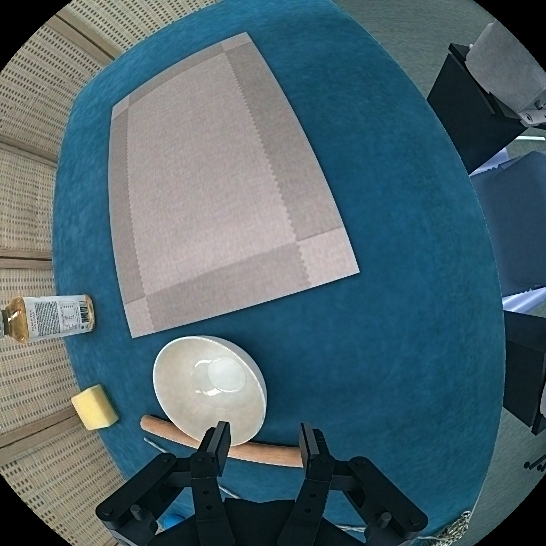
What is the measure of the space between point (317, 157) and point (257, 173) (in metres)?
0.07

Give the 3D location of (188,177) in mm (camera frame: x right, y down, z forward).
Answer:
(-104, -118, 258)

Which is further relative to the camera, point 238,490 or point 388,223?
point 238,490

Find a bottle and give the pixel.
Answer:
[39, 326]

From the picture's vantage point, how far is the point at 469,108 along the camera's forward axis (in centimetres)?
21.8

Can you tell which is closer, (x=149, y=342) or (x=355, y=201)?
(x=355, y=201)

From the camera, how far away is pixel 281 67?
0.787 ft

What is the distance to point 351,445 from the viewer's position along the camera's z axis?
0.698 ft

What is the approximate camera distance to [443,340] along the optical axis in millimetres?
196

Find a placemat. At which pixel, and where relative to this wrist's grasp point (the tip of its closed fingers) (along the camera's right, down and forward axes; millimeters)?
(245, 237), offset (-23, -149, 107)

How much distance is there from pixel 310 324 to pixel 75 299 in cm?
34.0

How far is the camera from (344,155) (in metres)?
0.22

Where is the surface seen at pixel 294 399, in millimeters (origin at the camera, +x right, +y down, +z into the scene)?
(23, 138, 229)

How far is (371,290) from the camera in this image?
8.48 inches

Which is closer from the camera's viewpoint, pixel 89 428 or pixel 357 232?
pixel 357 232

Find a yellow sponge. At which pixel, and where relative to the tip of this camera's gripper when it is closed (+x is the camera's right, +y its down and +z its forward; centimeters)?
(95, 409), offset (-28.6, 11.2, 12.6)

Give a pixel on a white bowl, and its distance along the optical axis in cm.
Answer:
(206, 379), 24.3 cm

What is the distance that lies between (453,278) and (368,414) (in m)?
0.17

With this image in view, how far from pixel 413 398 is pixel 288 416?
144 millimetres

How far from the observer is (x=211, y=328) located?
0.25m

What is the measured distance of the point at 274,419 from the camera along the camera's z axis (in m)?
0.23
